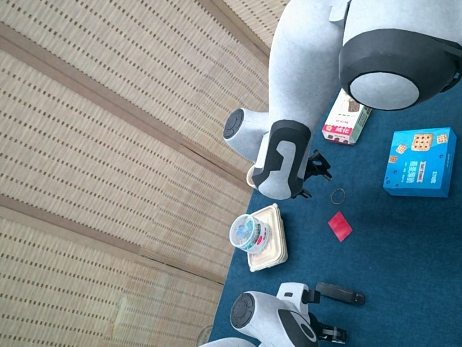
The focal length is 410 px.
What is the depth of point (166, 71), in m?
1.526
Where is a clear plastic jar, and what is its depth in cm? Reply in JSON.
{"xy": [262, 230], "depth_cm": 116.1}
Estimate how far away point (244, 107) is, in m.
1.758
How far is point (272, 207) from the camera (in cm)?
123.4
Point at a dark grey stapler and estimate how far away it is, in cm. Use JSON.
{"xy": [322, 286], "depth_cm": 105.1}
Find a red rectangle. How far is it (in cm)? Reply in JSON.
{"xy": [345, 229], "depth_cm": 111.3}
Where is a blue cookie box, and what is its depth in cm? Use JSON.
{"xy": [431, 161], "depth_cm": 98.2}
